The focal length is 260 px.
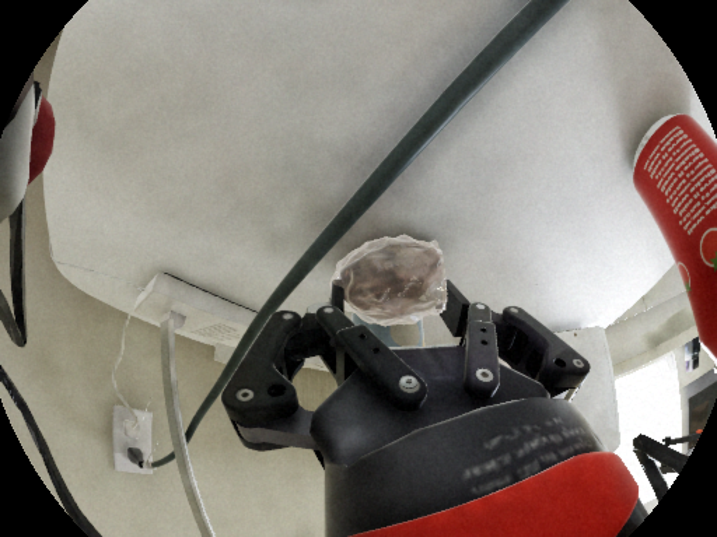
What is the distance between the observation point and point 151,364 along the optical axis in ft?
1.064

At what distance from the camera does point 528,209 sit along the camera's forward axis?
0.418 feet

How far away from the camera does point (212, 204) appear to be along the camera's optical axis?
0.121m

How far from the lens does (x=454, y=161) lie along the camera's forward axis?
0.103 meters

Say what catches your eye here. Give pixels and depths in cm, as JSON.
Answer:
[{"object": "dark cable", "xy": [454, 94], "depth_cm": 6.4}]

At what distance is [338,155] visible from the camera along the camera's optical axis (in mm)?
101

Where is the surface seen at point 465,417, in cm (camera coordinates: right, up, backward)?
(2.0, -2.7, -4.0)

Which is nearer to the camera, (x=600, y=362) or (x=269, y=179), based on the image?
(x=269, y=179)

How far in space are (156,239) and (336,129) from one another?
146mm

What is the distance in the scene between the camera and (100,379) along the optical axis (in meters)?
0.236

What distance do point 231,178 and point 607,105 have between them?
0.581 feet

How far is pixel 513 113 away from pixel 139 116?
153 millimetres

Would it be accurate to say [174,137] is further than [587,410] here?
No

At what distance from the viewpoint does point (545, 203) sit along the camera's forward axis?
0.122 meters

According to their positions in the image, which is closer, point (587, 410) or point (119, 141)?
point (119, 141)

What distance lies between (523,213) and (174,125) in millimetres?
182

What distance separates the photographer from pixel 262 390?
0.071m

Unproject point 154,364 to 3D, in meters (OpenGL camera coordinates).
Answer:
(-0.343, -0.162, -0.329)
